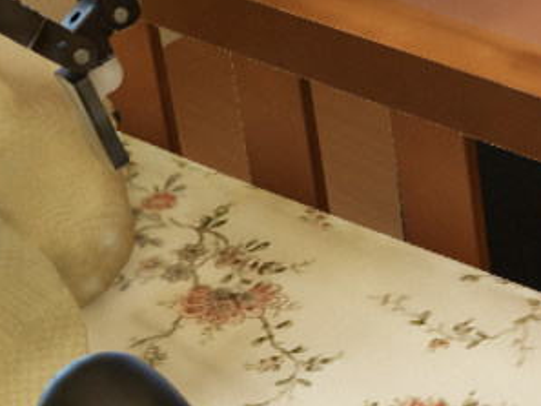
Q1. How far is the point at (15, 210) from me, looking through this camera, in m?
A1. 1.28 meters from the camera.

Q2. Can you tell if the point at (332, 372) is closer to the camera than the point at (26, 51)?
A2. yes

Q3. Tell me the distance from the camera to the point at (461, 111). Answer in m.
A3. Roughly 1.24 meters.

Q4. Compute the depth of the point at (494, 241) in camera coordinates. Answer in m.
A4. Estimated at 1.95 meters.

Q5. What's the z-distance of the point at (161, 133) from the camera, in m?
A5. It's roughly 1.39 meters from the lens.

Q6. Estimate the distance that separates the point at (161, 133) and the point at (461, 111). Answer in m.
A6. They're about 0.20 meters apart.

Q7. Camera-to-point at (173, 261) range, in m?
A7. I'd estimate 1.28 meters.

